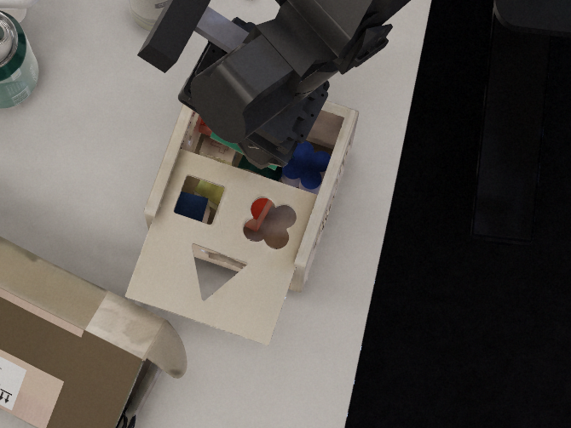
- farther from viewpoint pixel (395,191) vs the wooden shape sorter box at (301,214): Pixel (395,191)
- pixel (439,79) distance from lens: 2.64 m
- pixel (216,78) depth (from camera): 1.46 m
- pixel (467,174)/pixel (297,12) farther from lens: Pixel (467,174)
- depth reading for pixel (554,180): 2.61 m
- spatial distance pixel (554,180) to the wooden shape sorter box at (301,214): 0.97 m
